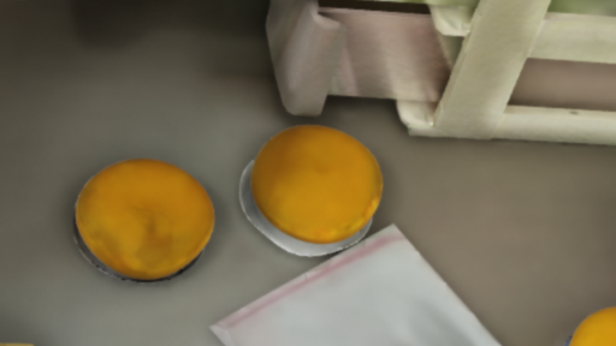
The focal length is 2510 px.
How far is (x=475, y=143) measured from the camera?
171.0 cm

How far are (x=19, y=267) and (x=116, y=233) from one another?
0.065 metres

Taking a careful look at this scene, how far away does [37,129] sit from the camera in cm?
163.5

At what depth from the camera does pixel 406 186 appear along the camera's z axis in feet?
5.485

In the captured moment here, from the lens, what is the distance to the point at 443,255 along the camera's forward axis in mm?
1642

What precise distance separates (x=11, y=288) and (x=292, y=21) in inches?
10.29

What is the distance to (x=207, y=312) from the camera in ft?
5.155

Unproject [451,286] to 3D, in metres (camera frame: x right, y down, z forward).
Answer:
(0.093, 0.074, 1.627)

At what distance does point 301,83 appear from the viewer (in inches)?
64.79

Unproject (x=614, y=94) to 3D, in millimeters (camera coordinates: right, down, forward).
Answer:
(209, -54, 1714)

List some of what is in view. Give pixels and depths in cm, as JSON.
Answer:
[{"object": "round golden-orange bun", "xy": [118, 206], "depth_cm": 156.3}]

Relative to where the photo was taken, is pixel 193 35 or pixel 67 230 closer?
pixel 67 230

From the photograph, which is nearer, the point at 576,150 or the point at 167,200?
the point at 167,200

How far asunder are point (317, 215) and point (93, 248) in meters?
0.145

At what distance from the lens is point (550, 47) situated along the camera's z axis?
1640 mm

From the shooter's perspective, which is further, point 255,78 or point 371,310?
point 255,78

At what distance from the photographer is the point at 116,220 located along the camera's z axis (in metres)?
1.557

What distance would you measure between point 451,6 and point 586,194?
0.171 meters
